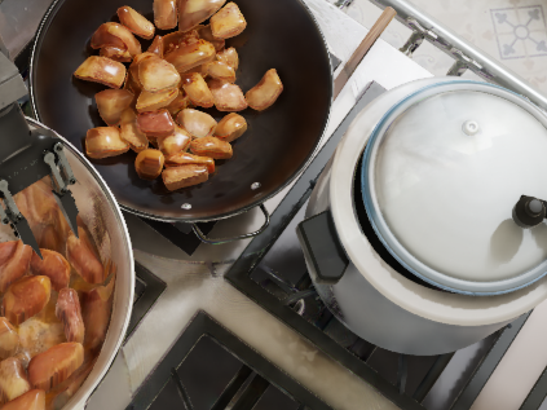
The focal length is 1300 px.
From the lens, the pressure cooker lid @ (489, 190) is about 1.28 meters away.
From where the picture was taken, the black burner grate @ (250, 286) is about 1.47 meters away.
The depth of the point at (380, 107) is 1.33 meters.
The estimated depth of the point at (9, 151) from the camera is 1.21 meters.
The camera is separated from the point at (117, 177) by 1.45 meters.
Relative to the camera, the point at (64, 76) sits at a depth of 1.46 meters.
